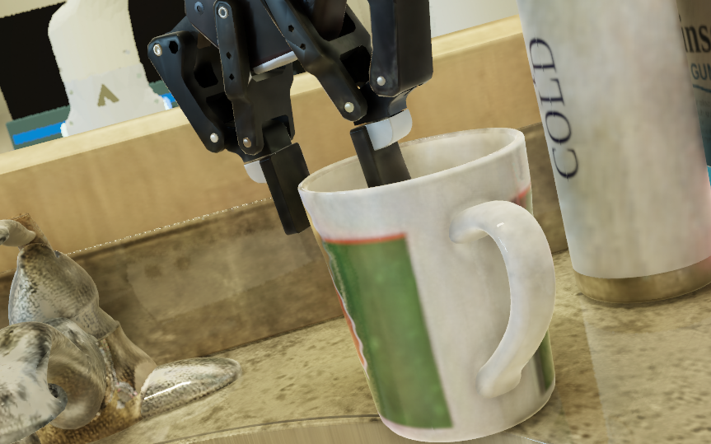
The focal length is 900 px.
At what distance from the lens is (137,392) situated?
0.459 m

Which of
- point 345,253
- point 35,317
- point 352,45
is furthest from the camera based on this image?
point 35,317

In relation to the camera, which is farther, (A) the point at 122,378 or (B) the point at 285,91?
(A) the point at 122,378

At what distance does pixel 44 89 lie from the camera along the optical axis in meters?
0.500

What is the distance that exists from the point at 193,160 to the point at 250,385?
13.1 cm

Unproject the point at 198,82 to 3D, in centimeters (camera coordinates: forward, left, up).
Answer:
(40.5, 7.1, 6.3)

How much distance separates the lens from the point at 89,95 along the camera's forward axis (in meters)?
0.504

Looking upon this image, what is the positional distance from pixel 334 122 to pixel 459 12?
9.9 centimetres

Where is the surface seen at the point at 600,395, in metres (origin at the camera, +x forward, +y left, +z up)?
(0.361, -0.098, -0.070)

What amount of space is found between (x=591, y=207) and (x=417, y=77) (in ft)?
0.447

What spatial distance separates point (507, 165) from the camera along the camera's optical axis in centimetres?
33.3

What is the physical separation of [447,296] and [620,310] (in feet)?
0.471

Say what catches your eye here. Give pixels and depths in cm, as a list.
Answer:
- mug (412, 253): 32.8 cm
- faucet (55, 287): 43.8 cm
- cylindrical container (587, 7): 40.6 cm

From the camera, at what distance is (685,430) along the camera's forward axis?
1.051 ft

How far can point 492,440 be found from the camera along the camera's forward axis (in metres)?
0.359

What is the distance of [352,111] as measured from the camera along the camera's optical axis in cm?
35.4

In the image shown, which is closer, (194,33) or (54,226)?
(194,33)

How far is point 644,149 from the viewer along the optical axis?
41.9cm
